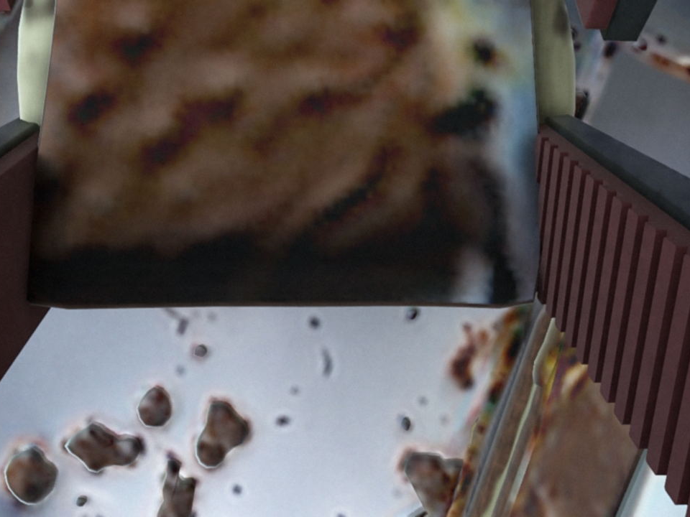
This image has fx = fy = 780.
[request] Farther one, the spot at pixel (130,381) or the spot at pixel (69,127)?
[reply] spot at pixel (130,381)
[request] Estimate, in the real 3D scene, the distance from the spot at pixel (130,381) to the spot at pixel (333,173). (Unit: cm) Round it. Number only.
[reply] 12
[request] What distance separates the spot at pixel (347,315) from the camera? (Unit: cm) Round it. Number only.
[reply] 20
